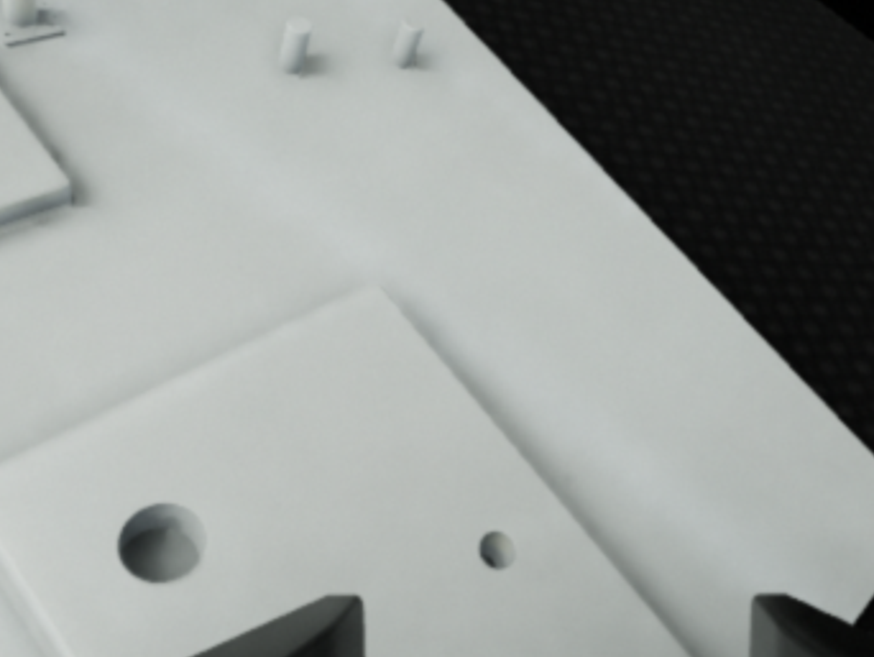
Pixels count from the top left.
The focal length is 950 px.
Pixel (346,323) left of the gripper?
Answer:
yes
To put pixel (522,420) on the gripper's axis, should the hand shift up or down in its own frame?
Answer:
down
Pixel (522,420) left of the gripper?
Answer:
yes
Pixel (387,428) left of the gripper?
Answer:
yes
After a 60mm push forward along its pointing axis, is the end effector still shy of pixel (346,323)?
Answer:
yes
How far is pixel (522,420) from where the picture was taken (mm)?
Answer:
about 263mm
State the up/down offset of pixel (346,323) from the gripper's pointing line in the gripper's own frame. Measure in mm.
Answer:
up by 19mm
